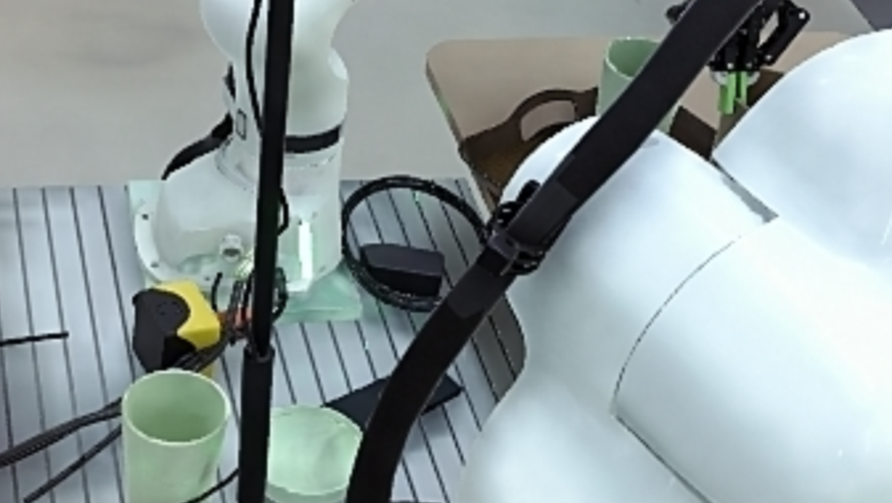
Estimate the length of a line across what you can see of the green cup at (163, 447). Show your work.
Actual size ≈ 7.9 cm
Opposite edges: (124, 447), (222, 447)
Apparent size = 222 − 124 = 98 px
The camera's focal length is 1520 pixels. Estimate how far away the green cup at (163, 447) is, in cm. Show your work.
Distance from the camera = focal length × actual size / apparent size = 1520 × 7.9 / 98 = 122.5 cm
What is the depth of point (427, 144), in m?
3.16
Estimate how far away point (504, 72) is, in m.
1.75
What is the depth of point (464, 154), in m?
1.58
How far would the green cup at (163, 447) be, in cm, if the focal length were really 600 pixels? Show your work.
Distance from the camera = focal length × actual size / apparent size = 600 × 7.9 / 98 = 48.4 cm
